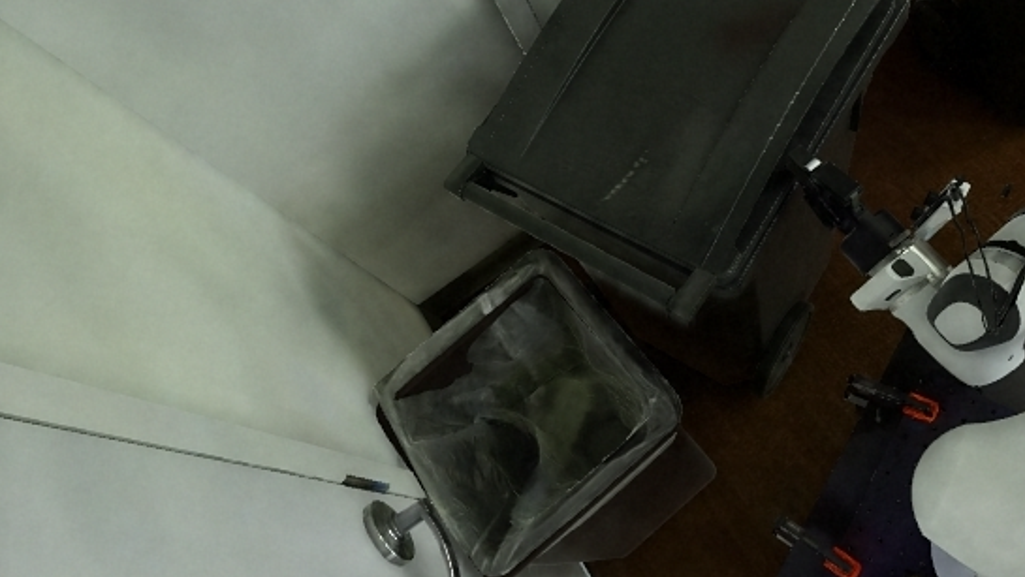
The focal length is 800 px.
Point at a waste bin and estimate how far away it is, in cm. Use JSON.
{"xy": [679, 468], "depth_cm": 145.1}
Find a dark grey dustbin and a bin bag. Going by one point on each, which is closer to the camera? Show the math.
Dark grey dustbin: at (685, 42), depth ≈ 112.8 cm
Bin bag: at (478, 470), depth ≈ 128.3 cm
Comparison: 112.8 < 128.3
Answer: dark grey dustbin
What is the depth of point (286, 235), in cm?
144.9
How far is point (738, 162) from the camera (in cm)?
103.5
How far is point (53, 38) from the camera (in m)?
1.043
